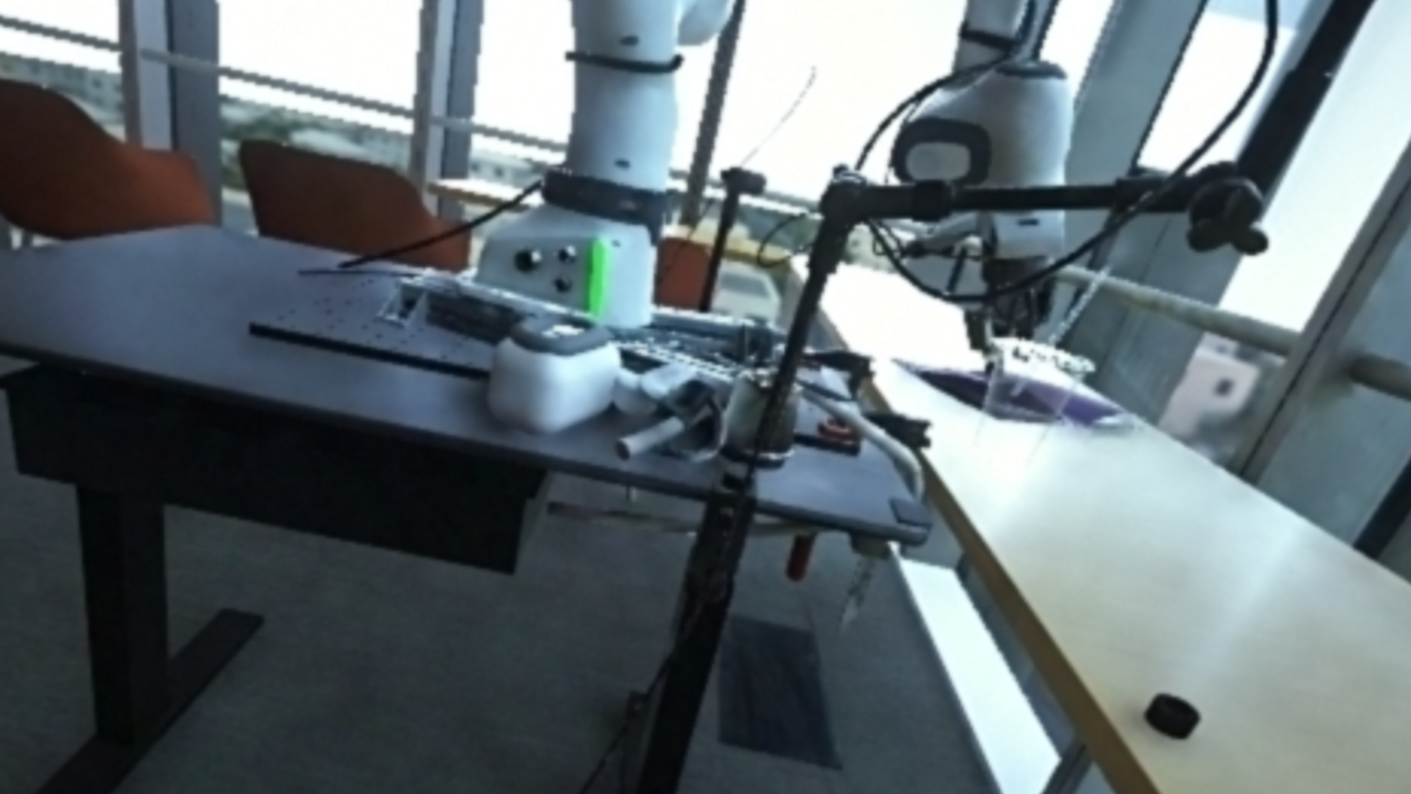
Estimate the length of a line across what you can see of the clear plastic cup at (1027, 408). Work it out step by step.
Physical span ~ 11.7 cm
Edges: (1010, 468), (1041, 362)
Apparent span = sqrt((1041 - 1010)**2 + (468 - 362)**2) = 110 px
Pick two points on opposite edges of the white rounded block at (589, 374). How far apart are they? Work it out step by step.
Physical span ~ 18.7 cm
Edges: (489, 374), (695, 374)
Apparent span = 695 - 489 = 206 px
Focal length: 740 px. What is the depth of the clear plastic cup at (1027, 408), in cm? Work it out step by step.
Distance from the camera = focal length * physical span / apparent span = 740 * 11.7 / 110 = 78.7 cm
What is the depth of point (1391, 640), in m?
0.581
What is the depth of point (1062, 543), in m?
0.629
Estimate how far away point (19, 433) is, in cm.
68.2
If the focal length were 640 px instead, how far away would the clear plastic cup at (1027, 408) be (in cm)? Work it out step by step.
Distance from the camera = focal length * physical span / apparent span = 640 * 11.7 / 110 = 68.1 cm
